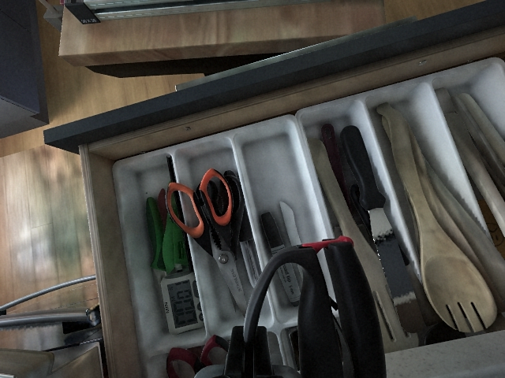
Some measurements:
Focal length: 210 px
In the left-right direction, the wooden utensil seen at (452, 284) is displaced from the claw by nine inches right.
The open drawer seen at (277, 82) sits ten inches from the gripper's fingertips.
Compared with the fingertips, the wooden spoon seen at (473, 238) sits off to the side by eleven inches right.
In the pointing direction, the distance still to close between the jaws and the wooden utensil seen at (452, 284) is five inches.
